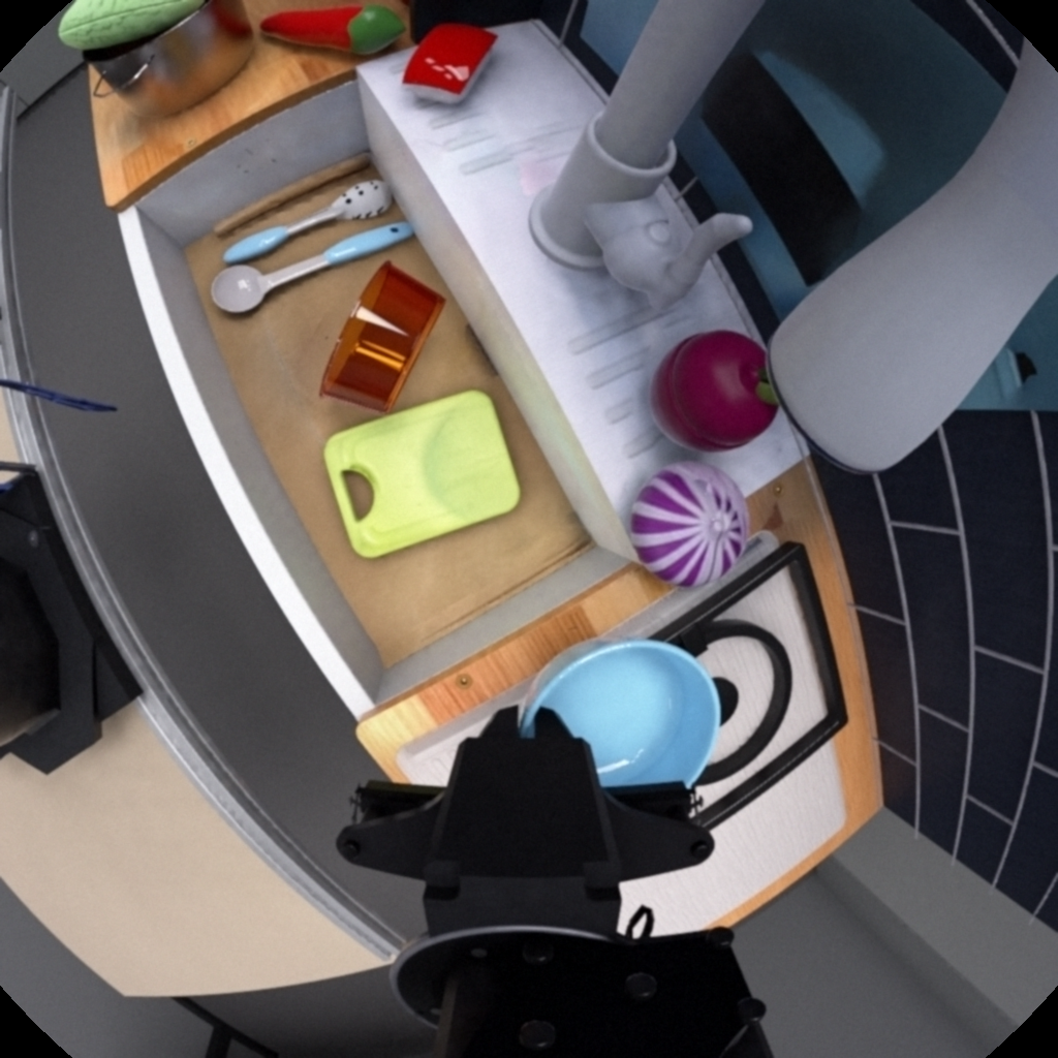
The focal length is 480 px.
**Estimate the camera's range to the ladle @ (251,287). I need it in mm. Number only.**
257

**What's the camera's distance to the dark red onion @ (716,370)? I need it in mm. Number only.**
167

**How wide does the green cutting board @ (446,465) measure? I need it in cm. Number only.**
10.7

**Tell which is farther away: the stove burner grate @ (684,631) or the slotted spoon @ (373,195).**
slotted spoon

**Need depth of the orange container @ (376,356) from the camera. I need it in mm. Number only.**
210

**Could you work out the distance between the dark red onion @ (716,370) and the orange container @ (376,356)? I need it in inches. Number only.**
5.9

